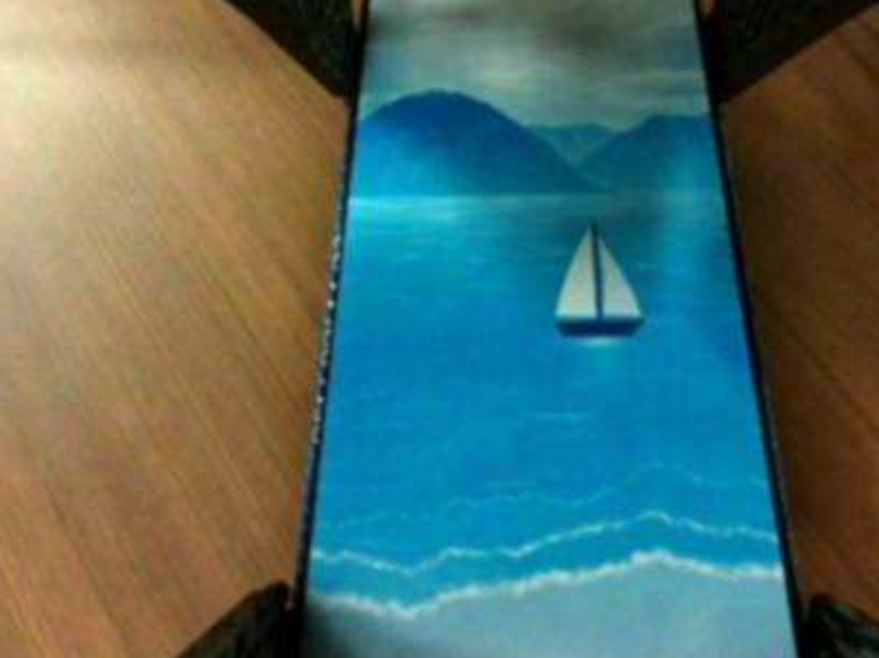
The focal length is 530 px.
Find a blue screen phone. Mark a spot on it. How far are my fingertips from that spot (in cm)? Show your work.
Where the fingertips would meet: pixel (539, 625), depth ≈ 8.2 cm
Blue screen phone: pixel (573, 412), depth ≈ 8.9 cm
Forward = object depth − fingertip depth = 8.9 − 8.2 = 0.7 cm
Right of the fingertips ≈ 0.7 cm
Down from the fingertips ≈ -3.1 cm
Straight-line distance = √(forward² + right² + down²) = √(0.7² + 0.7² + (-3.1)²) = 3.3 cm
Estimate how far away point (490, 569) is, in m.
0.082
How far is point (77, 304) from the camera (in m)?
0.132
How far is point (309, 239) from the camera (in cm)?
13.7
